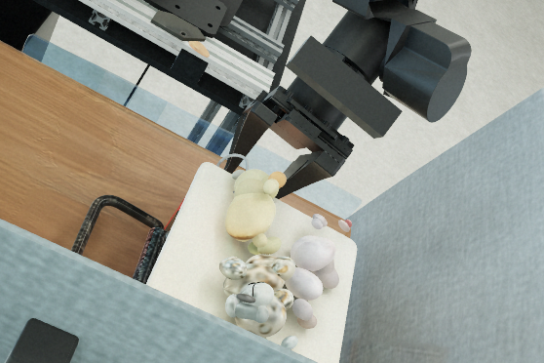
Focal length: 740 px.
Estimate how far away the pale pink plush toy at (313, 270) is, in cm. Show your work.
Actual span ≈ 7.1 cm
Edges: (303, 327), (320, 237)
Span in the image = sqrt((320 - 303)^2 + (327 - 237)^2) = 92 px
Distance = focal length * actual span / span in the image = 740 * 7.1 / 92 = 57.1 cm
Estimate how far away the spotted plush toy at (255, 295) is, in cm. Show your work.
Actual span ≈ 4.5 cm
Edges: (226, 295), (292, 295)
Span in the image = 292 - 226 = 66 px
Distance = focal length * actual span / span in the image = 740 * 4.5 / 66 = 50.5 cm
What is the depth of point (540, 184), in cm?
64.5
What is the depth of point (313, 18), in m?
2.39
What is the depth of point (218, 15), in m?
0.84
